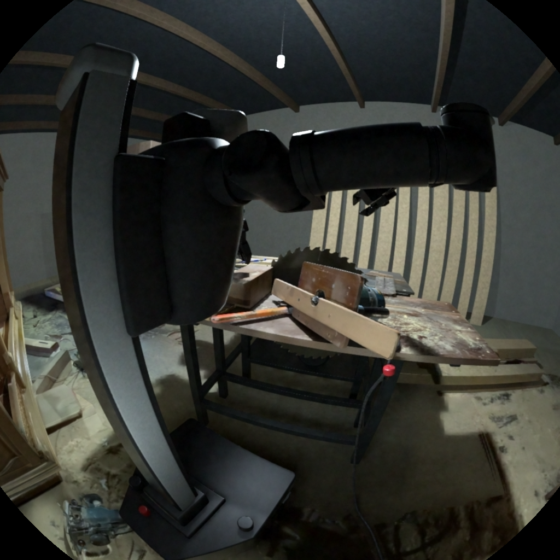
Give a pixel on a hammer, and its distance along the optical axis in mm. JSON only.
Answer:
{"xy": [266, 312], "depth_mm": 768}

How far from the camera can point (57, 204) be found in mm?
237

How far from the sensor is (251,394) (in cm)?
154.5

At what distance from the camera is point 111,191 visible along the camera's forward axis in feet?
0.850

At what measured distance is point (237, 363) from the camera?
1.874m

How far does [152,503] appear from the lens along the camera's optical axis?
0.490 m

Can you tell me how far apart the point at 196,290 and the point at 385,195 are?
554mm

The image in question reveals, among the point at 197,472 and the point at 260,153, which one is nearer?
the point at 260,153

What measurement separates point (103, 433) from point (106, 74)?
1.695 meters

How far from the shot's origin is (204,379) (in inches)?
64.76

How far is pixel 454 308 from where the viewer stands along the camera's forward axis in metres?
0.898

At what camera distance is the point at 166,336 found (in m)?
2.158

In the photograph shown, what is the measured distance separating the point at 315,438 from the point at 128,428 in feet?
3.171

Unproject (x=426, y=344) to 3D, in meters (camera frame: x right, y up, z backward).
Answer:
(0.452, -0.198, -0.624)

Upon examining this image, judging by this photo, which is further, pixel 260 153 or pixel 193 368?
pixel 193 368

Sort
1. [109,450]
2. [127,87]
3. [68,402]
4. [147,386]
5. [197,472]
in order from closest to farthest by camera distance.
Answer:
[127,87] < [147,386] < [197,472] < [109,450] < [68,402]

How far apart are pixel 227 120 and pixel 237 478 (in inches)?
44.85

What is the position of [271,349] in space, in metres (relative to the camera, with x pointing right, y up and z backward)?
(-0.061, -0.497, -1.674)
